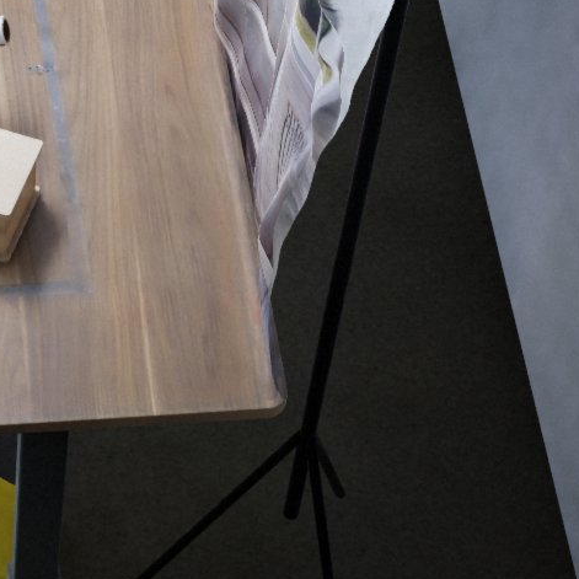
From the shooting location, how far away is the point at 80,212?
3.632m

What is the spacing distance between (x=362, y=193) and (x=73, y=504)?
1182mm

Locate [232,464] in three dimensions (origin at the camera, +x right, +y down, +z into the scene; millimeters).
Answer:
(-101, 311, 4434)

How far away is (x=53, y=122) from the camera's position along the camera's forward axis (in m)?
3.730

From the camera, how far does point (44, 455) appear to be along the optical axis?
351.8 cm

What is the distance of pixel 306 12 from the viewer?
3145mm

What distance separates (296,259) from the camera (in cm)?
472.8

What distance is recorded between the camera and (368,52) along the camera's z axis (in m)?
2.921

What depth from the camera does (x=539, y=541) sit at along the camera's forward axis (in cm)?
441.1

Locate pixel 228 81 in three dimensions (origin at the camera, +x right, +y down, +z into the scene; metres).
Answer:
(-0.095, -0.321, 3.818)

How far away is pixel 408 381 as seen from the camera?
4586 millimetres

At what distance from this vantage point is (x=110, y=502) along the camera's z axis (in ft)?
14.296

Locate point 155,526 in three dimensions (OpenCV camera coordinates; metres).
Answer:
(-0.234, 0.414, 4.338)

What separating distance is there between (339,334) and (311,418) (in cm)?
81.4
